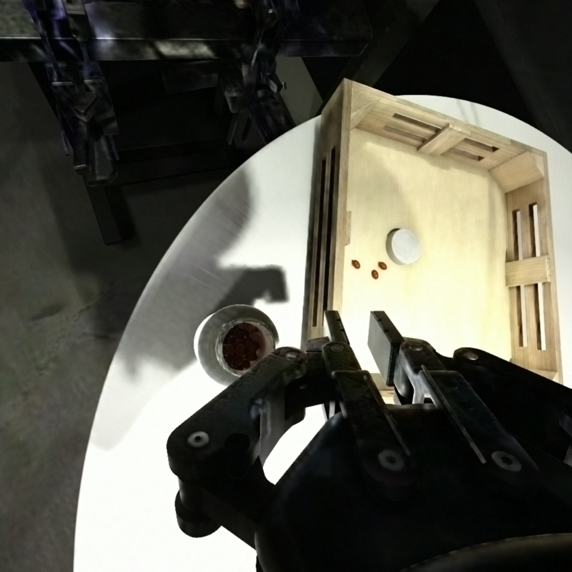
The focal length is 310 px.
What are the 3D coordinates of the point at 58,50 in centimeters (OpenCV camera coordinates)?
(-22.3, -23.1, 30.7)

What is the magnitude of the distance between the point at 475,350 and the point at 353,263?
209 mm

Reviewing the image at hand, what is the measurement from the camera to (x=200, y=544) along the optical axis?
0.25 metres

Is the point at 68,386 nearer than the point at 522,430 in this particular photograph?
No

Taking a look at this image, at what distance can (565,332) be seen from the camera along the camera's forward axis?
42.6cm

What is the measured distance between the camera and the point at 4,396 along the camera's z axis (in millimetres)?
1041

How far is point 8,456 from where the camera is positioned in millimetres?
1021

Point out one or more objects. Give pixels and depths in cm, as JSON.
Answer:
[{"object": "white cap", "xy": [410, 247], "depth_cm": 34.4}]

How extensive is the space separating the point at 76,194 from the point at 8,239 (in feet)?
0.91

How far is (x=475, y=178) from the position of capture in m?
0.41

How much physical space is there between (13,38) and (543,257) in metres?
0.58

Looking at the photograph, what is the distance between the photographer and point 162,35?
0.33 metres

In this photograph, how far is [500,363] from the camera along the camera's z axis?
113 mm

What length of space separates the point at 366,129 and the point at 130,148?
1.01 m

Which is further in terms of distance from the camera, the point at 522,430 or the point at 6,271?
the point at 6,271

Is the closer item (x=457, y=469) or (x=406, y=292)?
(x=457, y=469)

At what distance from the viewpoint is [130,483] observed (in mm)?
241

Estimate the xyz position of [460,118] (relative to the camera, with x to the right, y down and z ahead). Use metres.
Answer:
(0.233, -0.223, 0.416)
